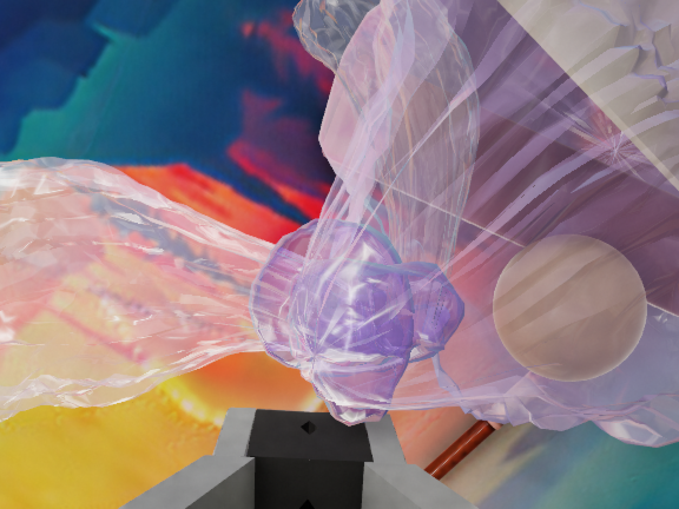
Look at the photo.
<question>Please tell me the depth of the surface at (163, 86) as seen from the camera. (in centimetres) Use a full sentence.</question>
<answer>Measured from the camera, the surface at (163, 86) is 20.2cm away.</answer>
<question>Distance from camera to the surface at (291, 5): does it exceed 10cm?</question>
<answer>Yes.</answer>
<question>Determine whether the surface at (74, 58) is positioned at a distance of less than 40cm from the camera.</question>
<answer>Yes.</answer>
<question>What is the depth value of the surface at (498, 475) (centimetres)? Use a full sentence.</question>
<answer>In camera coordinates, the surface at (498, 475) has a depth of 24.7cm.</answer>
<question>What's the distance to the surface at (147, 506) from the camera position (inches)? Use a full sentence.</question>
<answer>The camera sees the surface at (147, 506) at a depth of 2.3in.</answer>
